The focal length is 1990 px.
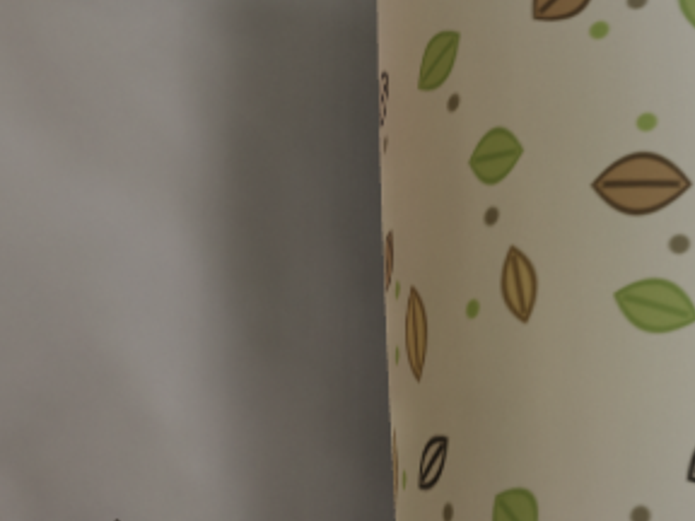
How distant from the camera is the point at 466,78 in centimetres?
14.9

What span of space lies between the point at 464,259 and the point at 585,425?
0.017 meters

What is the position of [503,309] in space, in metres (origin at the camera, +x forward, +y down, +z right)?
(0.142, 0.004, 0.011)

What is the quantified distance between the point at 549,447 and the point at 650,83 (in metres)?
0.027

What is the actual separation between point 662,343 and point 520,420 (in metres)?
0.012

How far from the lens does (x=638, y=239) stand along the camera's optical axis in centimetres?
13.6

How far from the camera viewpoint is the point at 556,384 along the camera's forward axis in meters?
0.137

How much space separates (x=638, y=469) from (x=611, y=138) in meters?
0.024

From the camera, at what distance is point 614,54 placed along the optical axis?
141 mm

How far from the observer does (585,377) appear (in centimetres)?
13.6

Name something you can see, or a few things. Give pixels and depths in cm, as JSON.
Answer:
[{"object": "leaf-patterned paper cup", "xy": [621, 227], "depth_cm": 13.7}]

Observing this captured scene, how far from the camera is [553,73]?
0.143m

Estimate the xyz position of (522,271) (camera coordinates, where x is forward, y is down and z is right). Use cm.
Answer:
(14.1, 0.1, 1.2)

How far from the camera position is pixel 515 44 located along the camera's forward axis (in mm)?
146

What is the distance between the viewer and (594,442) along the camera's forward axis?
13.4cm
